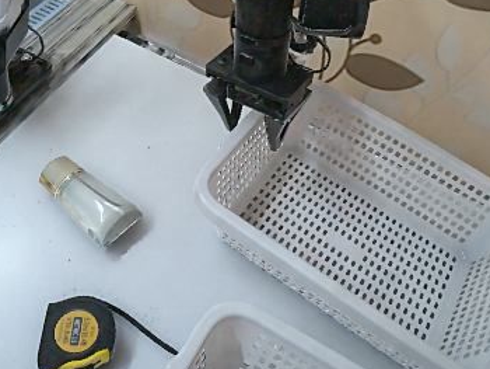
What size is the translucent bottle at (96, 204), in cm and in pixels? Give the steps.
Real span ≈ 9.0 cm
Edge pixels: (67, 175), (123, 231)
Span in pixels = √((123 − 67)² + (231 − 175)²) = 79 px
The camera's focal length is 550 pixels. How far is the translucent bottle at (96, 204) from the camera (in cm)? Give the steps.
Depth = focal length × real span ÷ span in pixels = 550 × 9.0 ÷ 79 = 62.7 cm
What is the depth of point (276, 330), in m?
0.48
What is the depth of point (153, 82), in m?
0.81
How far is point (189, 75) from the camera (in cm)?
83.6
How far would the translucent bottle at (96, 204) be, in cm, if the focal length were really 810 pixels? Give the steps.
Depth = focal length × real span ÷ span in pixels = 810 × 9.0 ÷ 79 = 92.3 cm
